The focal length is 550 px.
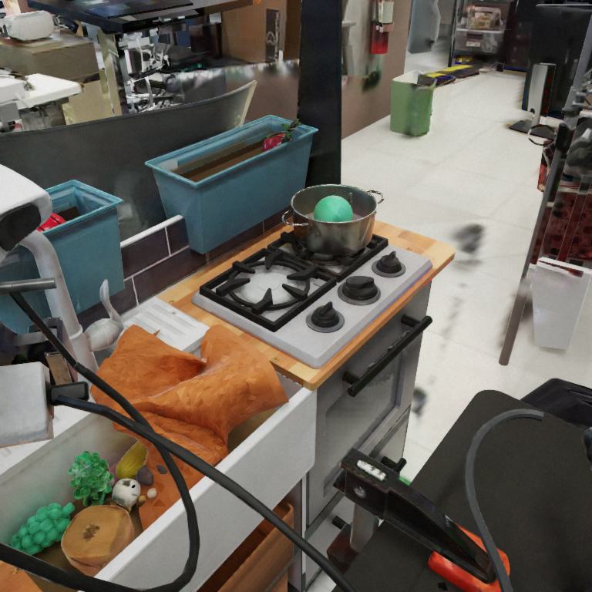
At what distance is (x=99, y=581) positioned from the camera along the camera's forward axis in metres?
0.20

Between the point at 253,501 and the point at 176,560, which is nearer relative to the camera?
the point at 253,501

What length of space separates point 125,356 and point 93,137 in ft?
0.99

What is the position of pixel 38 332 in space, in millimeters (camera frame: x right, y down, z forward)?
(-172, 24, 365)

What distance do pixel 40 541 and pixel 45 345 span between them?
31.6cm

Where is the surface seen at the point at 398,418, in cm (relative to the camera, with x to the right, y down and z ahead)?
(18.9, 22.7, 100.8)

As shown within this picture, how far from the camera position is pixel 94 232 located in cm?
61.0

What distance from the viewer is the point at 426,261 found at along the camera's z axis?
824 mm

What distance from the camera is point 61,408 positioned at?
60.4 cm

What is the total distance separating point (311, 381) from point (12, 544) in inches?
13.95

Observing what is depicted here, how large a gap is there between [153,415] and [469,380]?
1072mm

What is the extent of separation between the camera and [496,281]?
182.3 cm

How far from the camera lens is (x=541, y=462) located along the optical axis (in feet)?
1.26

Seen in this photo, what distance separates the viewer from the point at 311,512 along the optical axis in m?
0.82

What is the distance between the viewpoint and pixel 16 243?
0.31 meters

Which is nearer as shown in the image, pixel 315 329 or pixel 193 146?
pixel 315 329

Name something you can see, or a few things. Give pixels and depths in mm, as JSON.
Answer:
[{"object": "gray faucet lever", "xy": [105, 331], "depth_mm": 621}, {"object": "silver pot", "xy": [360, 234], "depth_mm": 782}, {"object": "teal planter box", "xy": [196, 176], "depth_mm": 799}]

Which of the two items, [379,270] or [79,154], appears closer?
[79,154]
